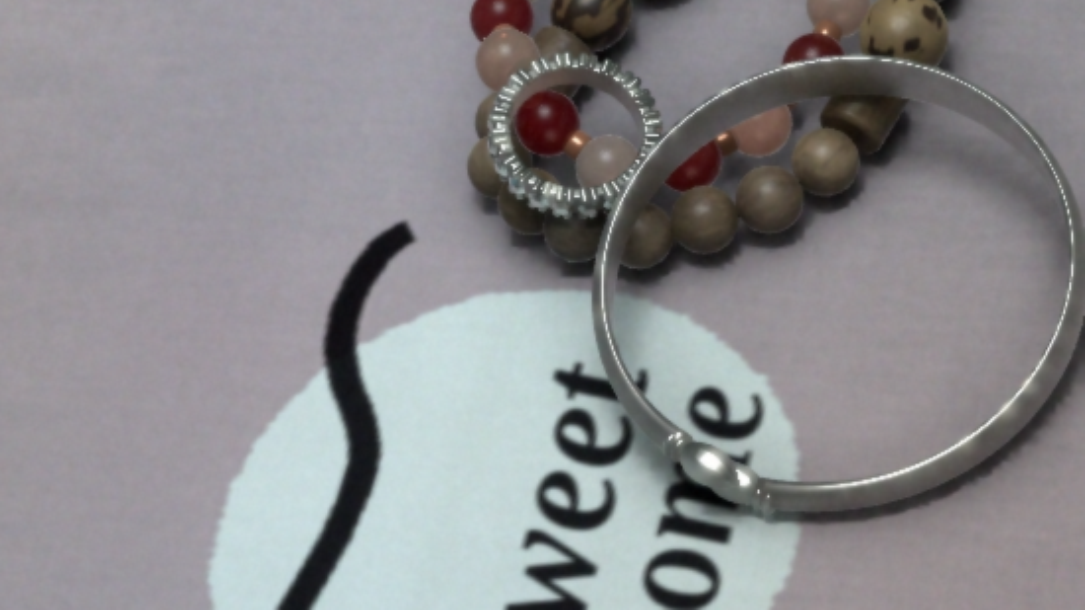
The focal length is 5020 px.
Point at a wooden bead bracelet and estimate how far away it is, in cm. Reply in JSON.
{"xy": [776, 200], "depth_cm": 60.3}
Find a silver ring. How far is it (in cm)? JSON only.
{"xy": [590, 76], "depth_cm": 61.3}
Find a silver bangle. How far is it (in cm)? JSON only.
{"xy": [949, 93], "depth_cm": 59.9}
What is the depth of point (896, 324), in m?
0.596
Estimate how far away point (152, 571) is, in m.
0.599
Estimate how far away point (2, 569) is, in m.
0.605
